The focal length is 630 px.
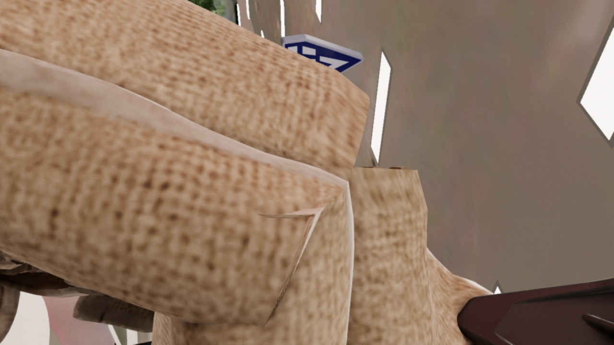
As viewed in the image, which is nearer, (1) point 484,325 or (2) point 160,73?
(2) point 160,73

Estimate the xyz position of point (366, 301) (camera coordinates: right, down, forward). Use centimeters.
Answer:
(1.2, 2.7, 13.1)

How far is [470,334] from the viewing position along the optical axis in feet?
0.59

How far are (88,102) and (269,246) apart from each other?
33mm

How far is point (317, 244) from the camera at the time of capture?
9.6 cm

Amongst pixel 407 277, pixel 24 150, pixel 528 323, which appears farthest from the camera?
pixel 528 323

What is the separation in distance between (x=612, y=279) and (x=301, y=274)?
12.7 centimetres

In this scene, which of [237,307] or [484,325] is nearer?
[237,307]

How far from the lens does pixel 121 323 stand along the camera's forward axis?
10.20 inches

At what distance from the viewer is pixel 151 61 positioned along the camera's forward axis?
121 mm

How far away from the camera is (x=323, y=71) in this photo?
14.3 centimetres

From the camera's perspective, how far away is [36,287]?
0.20m

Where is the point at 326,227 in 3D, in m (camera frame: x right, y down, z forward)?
(0.003, 0.009, 0.097)

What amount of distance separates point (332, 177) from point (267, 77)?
1.45 inches

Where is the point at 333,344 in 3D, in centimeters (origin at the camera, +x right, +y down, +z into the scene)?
(0.4, 2.8, 10.1)

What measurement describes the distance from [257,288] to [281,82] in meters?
0.06

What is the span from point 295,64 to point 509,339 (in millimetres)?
100

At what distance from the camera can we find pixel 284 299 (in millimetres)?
93

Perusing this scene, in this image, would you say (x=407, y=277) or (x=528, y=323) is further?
(x=528, y=323)

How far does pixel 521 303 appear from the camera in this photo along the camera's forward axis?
184 millimetres

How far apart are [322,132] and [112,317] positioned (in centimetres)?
16.4

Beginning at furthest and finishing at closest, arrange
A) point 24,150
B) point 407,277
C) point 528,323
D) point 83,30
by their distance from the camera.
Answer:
point 528,323
point 407,277
point 83,30
point 24,150

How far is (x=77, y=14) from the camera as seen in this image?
118 mm
